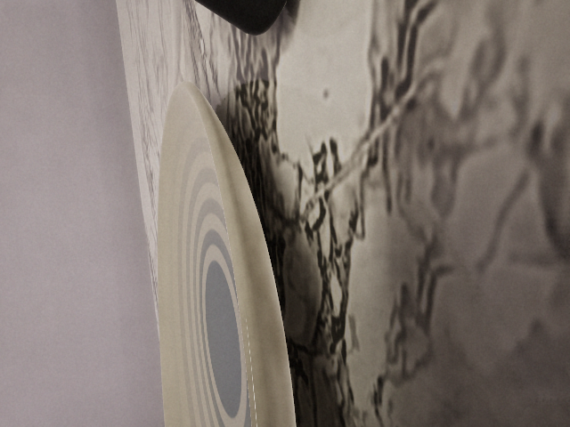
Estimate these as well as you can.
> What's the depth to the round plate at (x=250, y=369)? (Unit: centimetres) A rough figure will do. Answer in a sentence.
The z-distance from the camera to the round plate at (x=250, y=369) is 7cm.
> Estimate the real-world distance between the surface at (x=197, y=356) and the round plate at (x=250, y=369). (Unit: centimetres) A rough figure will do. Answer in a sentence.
The distance of the surface at (x=197, y=356) from the round plate at (x=250, y=369) is about 14cm.
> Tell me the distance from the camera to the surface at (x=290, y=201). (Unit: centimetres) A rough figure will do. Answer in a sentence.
The z-distance from the camera to the surface at (x=290, y=201) is 11cm.
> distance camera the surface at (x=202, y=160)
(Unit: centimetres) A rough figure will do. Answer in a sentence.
In this image, the depth of the surface at (x=202, y=160) is roughly 16cm.
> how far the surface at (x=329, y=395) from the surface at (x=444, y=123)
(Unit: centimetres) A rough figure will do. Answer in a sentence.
The vector from the surface at (x=329, y=395) to the surface at (x=444, y=123) has a length of 8cm.
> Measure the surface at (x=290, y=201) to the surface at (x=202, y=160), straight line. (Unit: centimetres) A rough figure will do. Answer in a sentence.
Going straight from the surface at (x=290, y=201) to the surface at (x=202, y=160) covers 6cm.
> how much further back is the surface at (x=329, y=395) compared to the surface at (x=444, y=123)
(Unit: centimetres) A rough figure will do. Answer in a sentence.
In this image, the surface at (x=329, y=395) is behind the surface at (x=444, y=123) by roughly 5cm.
